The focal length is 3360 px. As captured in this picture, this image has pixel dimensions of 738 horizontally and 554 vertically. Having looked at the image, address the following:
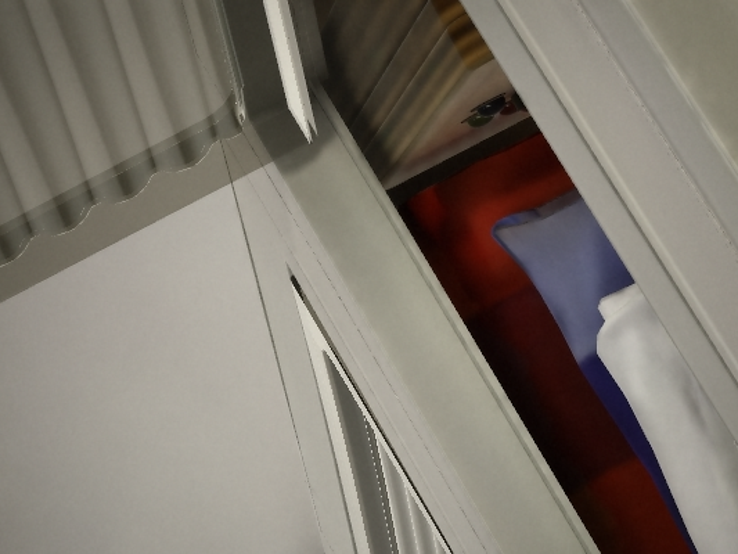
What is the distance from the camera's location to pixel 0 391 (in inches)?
35.71

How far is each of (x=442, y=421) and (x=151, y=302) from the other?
363mm

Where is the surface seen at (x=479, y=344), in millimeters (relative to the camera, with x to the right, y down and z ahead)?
(19, 12, 584)

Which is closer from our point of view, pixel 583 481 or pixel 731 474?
pixel 731 474

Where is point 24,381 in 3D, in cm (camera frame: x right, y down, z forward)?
(-9.3, 2.8, 90.8)

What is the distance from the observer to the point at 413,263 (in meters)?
0.570

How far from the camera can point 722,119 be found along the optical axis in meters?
0.283

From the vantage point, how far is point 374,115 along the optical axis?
0.573 metres

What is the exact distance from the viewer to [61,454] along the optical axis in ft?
2.948

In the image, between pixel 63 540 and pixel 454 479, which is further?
pixel 63 540

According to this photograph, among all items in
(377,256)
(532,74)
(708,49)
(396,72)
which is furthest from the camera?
(377,256)

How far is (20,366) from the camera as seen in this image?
90.9 cm

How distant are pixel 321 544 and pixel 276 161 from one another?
317mm

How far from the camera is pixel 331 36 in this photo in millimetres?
574

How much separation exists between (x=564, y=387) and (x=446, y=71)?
99 mm

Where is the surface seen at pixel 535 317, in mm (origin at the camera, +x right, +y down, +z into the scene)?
(29, 7, 577)

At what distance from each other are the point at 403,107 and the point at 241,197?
4.68 inches

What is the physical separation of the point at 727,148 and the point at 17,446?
63.3 cm

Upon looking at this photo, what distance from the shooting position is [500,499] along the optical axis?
1.811 ft

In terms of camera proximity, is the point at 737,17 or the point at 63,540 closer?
the point at 737,17

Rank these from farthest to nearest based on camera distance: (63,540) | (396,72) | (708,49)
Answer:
(63,540), (396,72), (708,49)

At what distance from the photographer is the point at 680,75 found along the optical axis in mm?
285

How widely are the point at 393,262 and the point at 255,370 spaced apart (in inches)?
13.26
